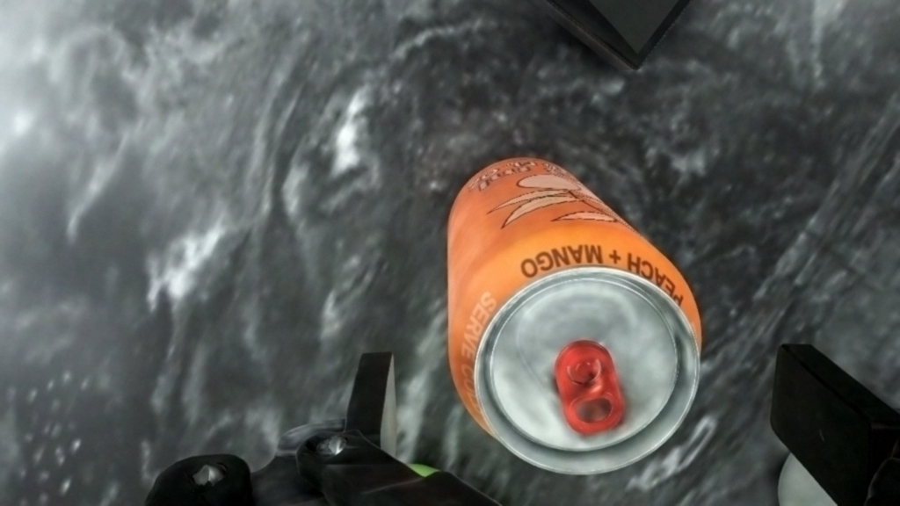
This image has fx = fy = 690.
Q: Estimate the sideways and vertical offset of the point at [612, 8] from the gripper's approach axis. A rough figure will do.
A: Move the gripper 3 cm right and 9 cm up.
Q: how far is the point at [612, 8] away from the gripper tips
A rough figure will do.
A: Approximately 15 cm.
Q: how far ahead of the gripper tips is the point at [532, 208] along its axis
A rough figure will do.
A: Looks like 4 cm.
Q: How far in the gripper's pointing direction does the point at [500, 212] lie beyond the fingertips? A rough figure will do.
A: Roughly 5 cm ahead of the tips.
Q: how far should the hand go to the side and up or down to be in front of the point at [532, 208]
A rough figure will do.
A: About 1 cm left and 3 cm up.
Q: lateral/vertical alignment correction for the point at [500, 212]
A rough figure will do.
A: Roughly 2 cm left and 3 cm up.
